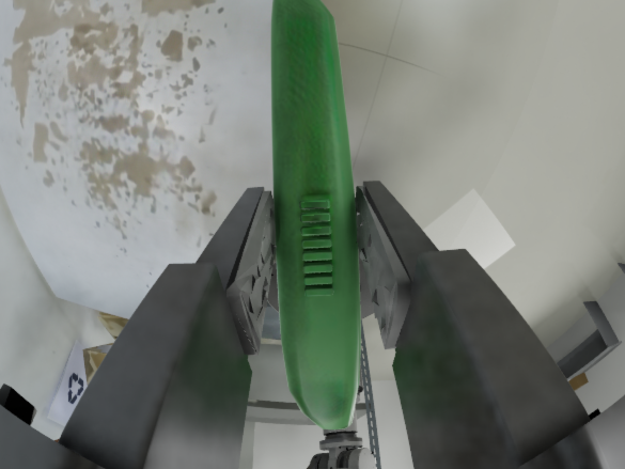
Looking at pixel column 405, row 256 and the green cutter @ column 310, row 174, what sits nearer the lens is pixel column 405, row 256.
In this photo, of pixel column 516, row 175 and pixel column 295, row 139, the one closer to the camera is pixel column 295, row 139.
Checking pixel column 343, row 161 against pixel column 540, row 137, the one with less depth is pixel column 343, row 161.
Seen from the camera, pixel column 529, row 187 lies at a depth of 47.3 inches.
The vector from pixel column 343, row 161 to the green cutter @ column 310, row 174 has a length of 0.3 inches.
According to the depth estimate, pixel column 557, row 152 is 41.5 inches from the camera.
